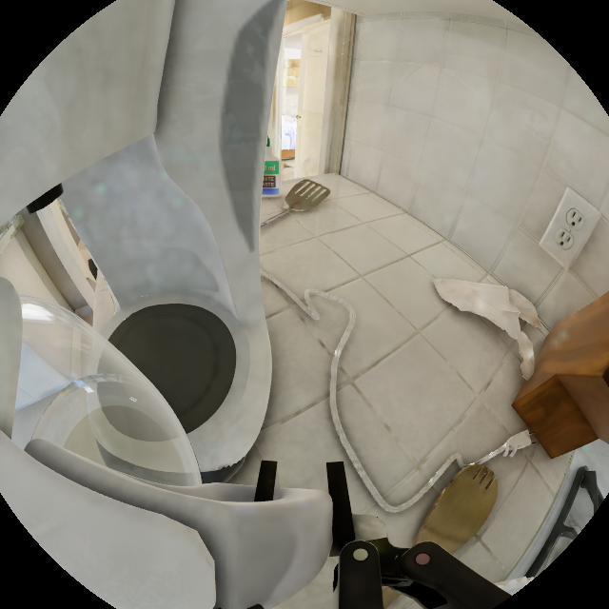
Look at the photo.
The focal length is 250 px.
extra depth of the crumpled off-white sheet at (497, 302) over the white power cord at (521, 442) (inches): 5
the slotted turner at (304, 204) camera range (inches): 18
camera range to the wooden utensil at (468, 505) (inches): 5
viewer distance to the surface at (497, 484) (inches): 5
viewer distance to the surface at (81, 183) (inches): 4
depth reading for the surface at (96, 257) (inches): 6
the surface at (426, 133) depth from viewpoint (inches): 14
